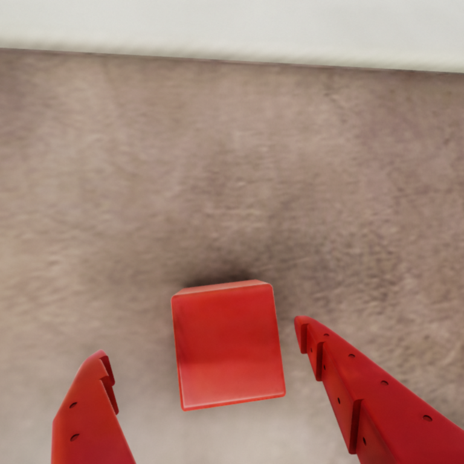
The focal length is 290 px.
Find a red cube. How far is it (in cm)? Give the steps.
Pixel: (222, 361)
Endpoints: (175, 351), (279, 337)
Apparent size = sqrt((279 - 175)^2 + (351 - 337)^2) = 105 px
Actual size: about 3.5 cm
Distance from the camera = focal length * actual size / apparent size = 290 * 3.5 / 105 = 9.7 cm
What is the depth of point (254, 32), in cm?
16.1
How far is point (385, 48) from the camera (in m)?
0.171
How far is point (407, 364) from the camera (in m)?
0.139
